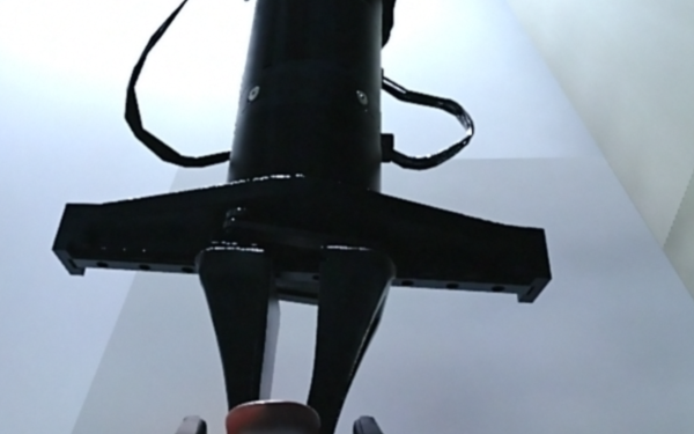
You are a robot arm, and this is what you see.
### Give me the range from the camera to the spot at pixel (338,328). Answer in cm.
Its depth is about 17.9 cm.

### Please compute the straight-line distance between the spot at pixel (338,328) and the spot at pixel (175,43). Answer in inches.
About 75.2 in, straight-line.

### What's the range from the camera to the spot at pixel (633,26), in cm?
120.6 cm, roughly.

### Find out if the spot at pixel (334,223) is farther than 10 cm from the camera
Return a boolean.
True

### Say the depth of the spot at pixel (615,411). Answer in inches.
32.7 in or so.

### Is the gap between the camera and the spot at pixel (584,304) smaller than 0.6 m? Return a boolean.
False

